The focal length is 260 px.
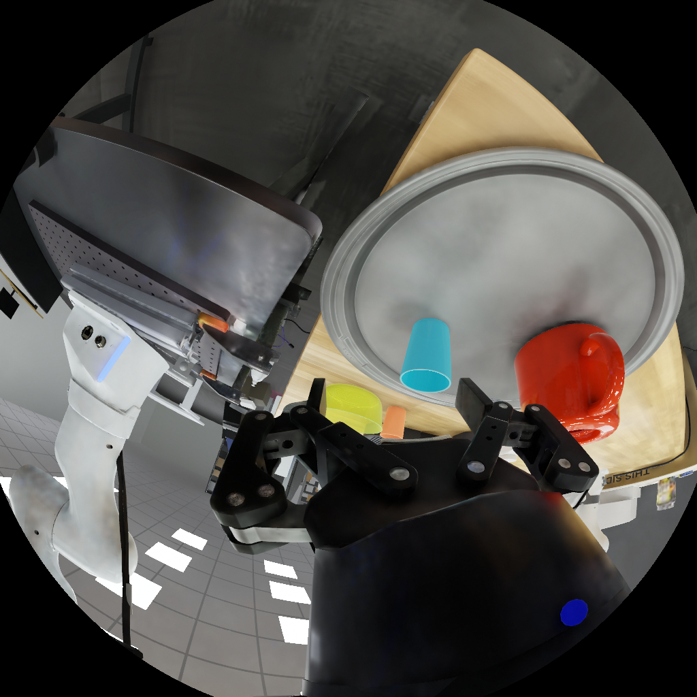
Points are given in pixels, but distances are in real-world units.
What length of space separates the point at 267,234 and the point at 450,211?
126mm

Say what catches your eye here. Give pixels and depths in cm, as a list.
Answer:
- blue cup (435, 348): 19.0 cm

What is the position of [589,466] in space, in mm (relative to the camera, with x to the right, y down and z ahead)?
(93, 46, 61)

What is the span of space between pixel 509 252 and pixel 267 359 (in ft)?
0.845

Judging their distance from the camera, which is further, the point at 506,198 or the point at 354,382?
the point at 354,382

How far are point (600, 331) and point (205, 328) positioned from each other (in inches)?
15.70

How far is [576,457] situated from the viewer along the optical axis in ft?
0.220

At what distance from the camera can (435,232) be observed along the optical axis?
0.143 meters

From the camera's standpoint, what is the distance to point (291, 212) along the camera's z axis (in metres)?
0.160

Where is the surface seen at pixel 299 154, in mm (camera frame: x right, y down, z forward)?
(-172, -688, 719)

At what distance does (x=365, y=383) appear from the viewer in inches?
14.51

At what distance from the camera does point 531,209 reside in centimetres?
10.6

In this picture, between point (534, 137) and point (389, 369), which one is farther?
point (389, 369)

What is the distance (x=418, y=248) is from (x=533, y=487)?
0.149 metres

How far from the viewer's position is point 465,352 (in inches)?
9.41

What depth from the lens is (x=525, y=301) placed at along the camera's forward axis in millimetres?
162

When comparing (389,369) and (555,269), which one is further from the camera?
(389,369)

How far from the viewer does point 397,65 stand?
0.393 metres
